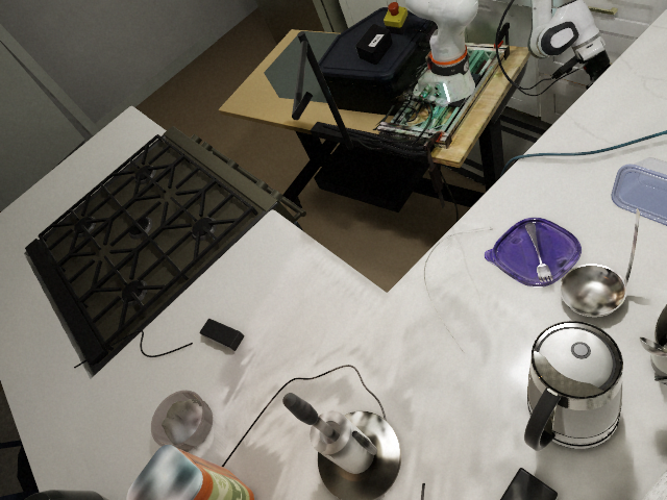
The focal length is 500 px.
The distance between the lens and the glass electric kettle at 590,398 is 0.73 metres.
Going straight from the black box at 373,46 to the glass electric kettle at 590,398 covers 1.40 metres.
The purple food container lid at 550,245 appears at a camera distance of 1.14 metres.
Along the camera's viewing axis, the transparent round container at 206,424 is 1.16 metres out.
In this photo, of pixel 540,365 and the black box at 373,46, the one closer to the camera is pixel 540,365.
